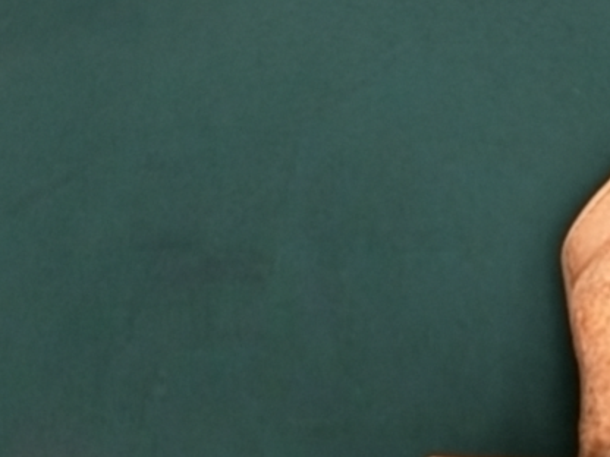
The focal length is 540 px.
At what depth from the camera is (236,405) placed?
230mm

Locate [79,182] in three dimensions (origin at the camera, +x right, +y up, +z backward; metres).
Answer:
(-0.122, 0.027, -0.278)

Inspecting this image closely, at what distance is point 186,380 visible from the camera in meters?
0.239

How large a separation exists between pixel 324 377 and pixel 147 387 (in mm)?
88

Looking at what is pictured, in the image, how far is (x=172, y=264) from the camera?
0.252 metres

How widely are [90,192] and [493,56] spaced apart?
0.685 feet

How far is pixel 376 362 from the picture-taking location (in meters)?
0.217

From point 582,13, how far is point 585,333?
0.156 m

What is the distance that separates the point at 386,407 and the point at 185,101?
175mm

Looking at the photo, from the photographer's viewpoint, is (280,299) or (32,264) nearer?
(280,299)

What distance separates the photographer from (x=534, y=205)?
21.2cm

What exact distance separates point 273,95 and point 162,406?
15.2 cm

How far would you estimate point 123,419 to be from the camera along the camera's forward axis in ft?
0.803

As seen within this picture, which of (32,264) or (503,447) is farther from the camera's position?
(32,264)

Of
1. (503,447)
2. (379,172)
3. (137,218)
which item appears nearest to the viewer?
(503,447)

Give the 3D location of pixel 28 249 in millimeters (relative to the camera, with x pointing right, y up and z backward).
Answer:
(-156, -6, -281)

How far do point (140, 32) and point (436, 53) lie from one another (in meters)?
0.164

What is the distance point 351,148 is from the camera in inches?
9.39

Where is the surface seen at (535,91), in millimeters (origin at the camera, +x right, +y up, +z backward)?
(99, 64, -222)

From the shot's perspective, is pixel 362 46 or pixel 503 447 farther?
pixel 362 46

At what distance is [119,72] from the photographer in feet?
0.938

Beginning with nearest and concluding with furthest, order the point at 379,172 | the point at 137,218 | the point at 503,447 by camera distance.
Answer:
the point at 503,447, the point at 379,172, the point at 137,218

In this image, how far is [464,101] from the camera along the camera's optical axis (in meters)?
0.229
